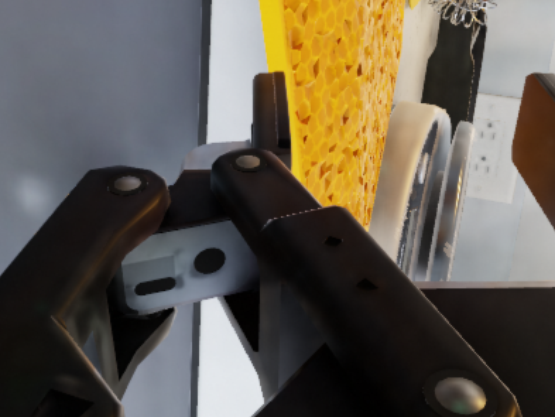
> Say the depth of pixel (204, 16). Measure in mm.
I'd say 256 millimetres.
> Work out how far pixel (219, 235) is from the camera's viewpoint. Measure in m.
The depth is 0.118 metres.
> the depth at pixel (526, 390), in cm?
Looks like 8.3 centimetres.
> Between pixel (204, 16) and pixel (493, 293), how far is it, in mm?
Roughly 183 millimetres in a straight line.
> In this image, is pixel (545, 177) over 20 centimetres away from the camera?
Nope.
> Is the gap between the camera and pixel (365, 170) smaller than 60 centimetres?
Yep.
